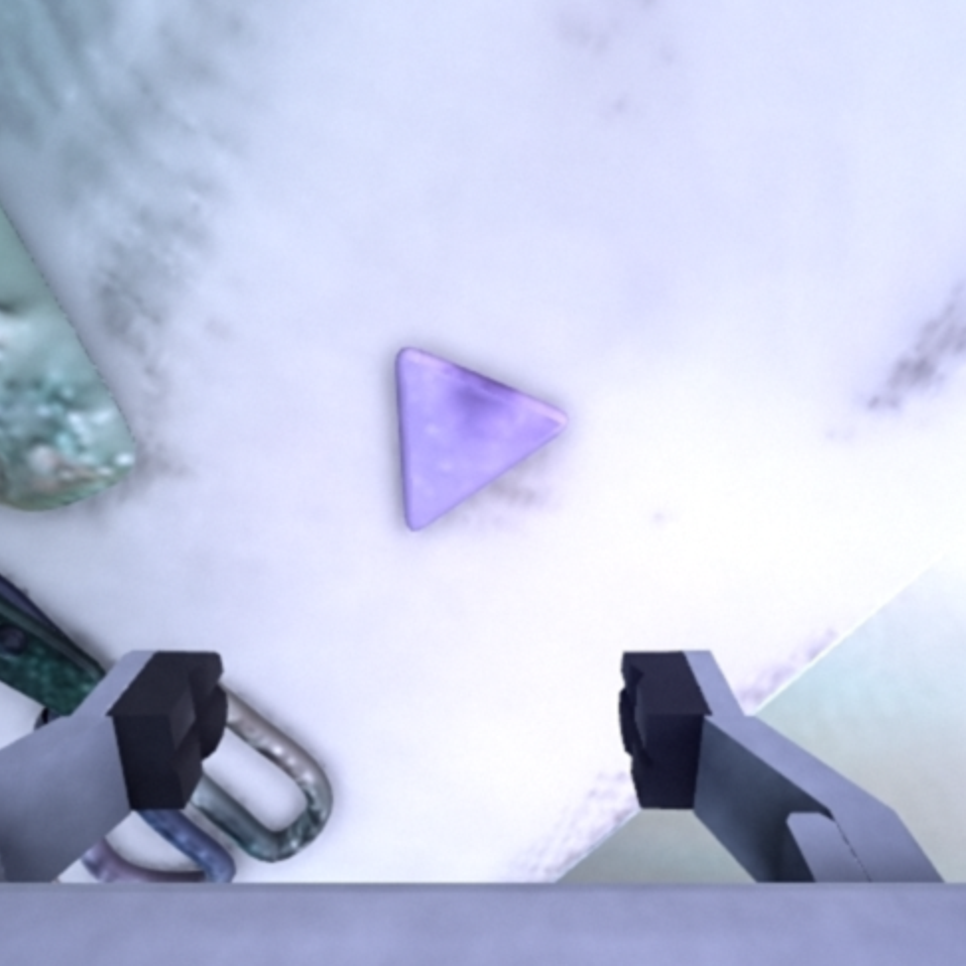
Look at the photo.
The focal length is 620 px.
[INFO] the surface at (30, 481) side relative to gripper (left/right): left
[INFO] end effector approach distance the surface at (328, 187) (millimeters): 88
[INFO] gripper lateral delta to the surface at (576, 772) (millimeters; count right as positive): +44
